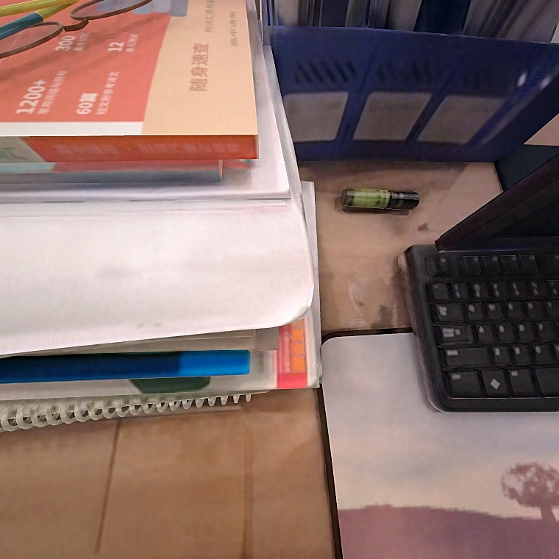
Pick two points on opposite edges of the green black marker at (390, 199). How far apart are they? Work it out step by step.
Actual span: about 5.7 cm
Opposite edges: (367, 198), (419, 201)
Span in pixels = sqrt((419 - 367)^2 + (201 - 198)^2) = 52 px
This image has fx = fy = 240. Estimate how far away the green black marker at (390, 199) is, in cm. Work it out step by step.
Distance = focal length * actual span / span in pixels = 240 * 5.7 / 52 = 26.3 cm
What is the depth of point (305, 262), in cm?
12.4
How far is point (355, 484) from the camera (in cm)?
19.5
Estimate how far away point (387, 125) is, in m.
0.255
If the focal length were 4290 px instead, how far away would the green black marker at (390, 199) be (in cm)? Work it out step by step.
Distance = focal length * actual span / span in pixels = 4290 * 5.7 / 52 = 470.2 cm
